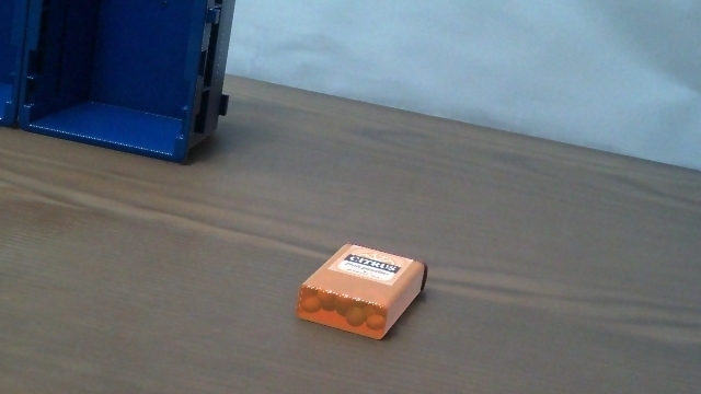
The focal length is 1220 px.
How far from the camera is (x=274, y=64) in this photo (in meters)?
0.902

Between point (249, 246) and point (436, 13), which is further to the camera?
point (436, 13)

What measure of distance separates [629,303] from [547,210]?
13.5 centimetres

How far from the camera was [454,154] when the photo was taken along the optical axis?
0.786 metres

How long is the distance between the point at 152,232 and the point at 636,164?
406 millimetres

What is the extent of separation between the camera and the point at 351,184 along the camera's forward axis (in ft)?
2.243

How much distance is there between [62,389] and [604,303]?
0.267 meters

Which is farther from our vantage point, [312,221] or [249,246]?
[312,221]

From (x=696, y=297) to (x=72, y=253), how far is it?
0.297 meters

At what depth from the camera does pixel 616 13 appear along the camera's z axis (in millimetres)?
842

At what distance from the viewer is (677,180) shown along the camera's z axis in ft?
2.685

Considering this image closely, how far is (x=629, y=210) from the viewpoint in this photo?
725 millimetres

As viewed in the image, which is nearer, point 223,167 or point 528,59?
point 223,167

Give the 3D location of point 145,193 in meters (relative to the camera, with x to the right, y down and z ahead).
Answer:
(-0.102, -0.002, 0.610)

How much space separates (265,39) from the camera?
89.9 cm

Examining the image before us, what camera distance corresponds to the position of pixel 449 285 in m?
0.555

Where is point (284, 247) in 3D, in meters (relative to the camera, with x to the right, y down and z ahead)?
(-0.031, 0.024, 0.567)

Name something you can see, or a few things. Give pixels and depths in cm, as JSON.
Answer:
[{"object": "orange candy box", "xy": [353, 296], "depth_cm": 48.2}]
